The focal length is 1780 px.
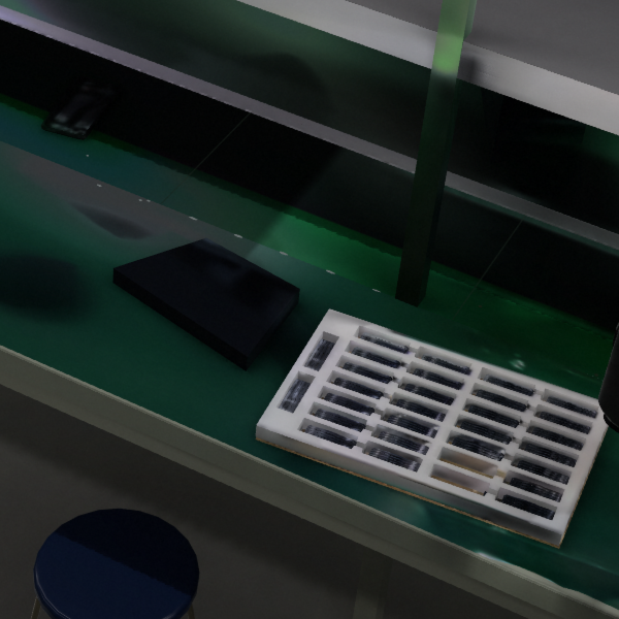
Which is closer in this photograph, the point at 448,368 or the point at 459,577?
the point at 459,577

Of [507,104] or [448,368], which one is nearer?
[448,368]

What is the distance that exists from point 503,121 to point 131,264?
25.92 inches

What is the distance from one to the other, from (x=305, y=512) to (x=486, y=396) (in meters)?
0.300

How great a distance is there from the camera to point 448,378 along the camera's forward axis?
8.039 feet

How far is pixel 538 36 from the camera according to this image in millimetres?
2304

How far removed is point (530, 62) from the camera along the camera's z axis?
225.7 centimetres

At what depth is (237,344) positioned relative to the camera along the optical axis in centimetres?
244.5

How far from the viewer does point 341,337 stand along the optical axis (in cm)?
247.9

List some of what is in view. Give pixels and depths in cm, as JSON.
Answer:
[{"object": "flat black box", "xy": [218, 289], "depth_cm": 252.7}, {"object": "white tray", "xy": [544, 434], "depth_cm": 238.3}]

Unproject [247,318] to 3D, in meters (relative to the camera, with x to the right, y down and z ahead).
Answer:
(-0.087, 0.012, 2.486)

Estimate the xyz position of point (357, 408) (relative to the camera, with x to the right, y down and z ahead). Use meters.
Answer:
(0.064, 0.132, 2.391)

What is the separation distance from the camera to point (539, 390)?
2.435 meters

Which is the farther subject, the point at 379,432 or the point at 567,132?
the point at 567,132

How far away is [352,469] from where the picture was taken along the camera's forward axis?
7.603 ft

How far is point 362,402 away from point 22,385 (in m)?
0.474

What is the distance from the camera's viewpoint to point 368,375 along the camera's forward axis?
96.00 inches

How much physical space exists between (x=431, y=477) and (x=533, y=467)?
0.443 feet
